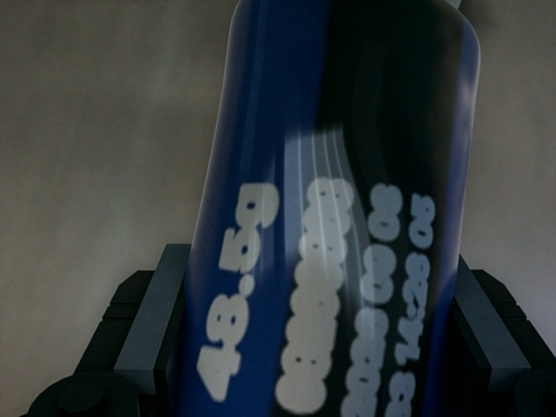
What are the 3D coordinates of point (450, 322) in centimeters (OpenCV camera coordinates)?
(2.5, 1.7, 8.3)

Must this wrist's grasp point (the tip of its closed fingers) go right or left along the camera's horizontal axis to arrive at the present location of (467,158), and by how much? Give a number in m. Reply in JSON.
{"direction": "right", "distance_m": 0.025}

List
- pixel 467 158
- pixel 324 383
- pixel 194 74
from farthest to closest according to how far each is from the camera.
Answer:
pixel 194 74 → pixel 467 158 → pixel 324 383

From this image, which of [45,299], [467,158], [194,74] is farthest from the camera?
[194,74]

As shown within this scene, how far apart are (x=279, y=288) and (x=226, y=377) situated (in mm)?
14

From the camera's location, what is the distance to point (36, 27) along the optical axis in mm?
159

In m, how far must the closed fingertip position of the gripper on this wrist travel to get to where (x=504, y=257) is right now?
0.064

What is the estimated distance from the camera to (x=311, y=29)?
8.3 centimetres

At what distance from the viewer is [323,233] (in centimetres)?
7.5

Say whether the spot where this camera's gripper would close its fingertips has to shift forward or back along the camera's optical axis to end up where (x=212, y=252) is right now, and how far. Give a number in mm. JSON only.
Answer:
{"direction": "back", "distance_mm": 22}

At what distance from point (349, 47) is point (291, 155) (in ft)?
0.059

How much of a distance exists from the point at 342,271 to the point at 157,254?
0.248 feet

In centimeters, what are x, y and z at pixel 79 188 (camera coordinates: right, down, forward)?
(-5.1, -0.5, 14.4)

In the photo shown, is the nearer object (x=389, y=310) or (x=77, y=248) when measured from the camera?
(x=389, y=310)

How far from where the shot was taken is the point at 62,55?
0.512 feet

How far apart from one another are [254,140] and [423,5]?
3.3 cm

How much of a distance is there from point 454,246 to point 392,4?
0.038m

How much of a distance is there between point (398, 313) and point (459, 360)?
0.013m

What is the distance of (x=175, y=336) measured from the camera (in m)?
0.077

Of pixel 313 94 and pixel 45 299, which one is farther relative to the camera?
pixel 45 299

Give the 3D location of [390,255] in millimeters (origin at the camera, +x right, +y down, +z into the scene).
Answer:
(15, 6, 76)

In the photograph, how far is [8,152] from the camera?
14.6cm

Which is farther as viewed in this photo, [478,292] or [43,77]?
[43,77]

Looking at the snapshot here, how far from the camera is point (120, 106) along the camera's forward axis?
0.497ft

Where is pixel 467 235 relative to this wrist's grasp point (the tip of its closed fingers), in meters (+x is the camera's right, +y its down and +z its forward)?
(0.042, -0.010, 0.039)

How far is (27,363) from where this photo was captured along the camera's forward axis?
13.0 cm

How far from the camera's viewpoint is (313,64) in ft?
0.268
